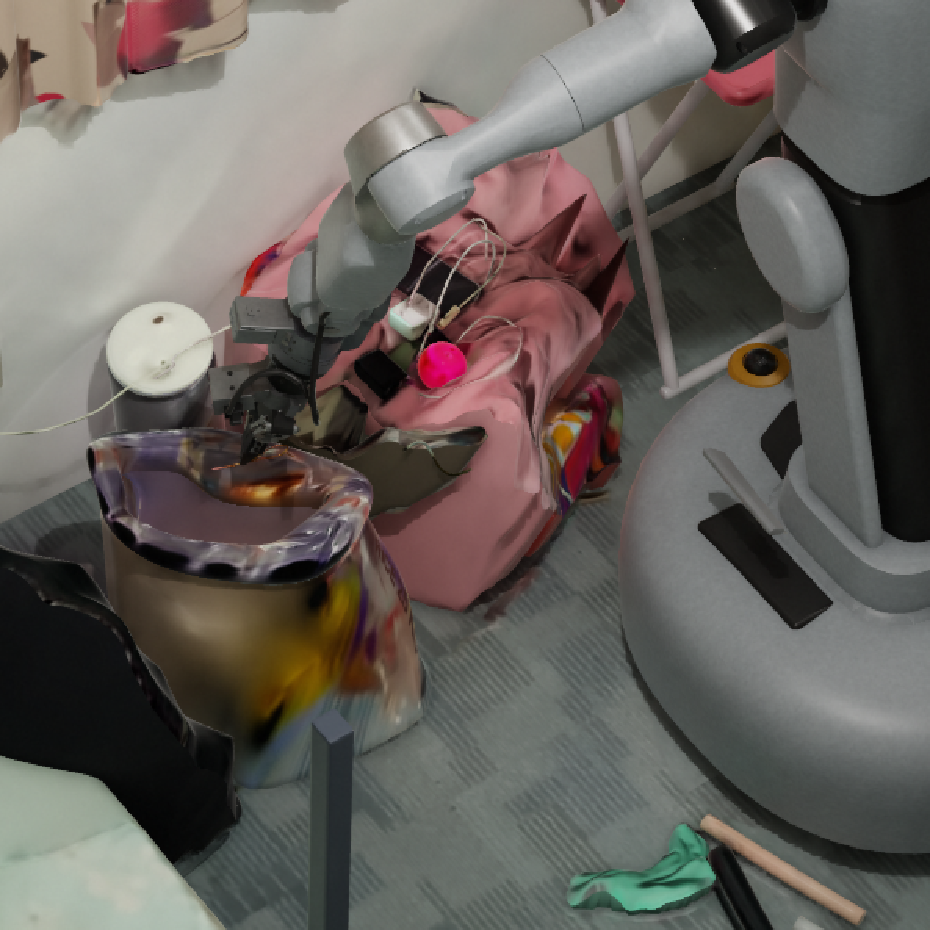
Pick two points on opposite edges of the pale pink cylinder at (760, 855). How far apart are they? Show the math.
True size ~ 21.1 cm
Opposite edges: (702, 820), (862, 919)
Size in the image = sqrt((862 - 702)**2 + (919 - 820)**2) = 188 px
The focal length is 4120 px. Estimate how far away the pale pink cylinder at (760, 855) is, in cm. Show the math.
Depth = focal length * true size / size in the image = 4120 * 21.1 / 188 = 462.4 cm
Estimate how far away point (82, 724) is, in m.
4.375
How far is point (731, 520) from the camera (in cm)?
457.0
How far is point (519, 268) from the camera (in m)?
4.737
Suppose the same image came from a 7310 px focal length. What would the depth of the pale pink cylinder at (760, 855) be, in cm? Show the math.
Depth = focal length * true size / size in the image = 7310 * 21.1 / 188 = 820.4 cm
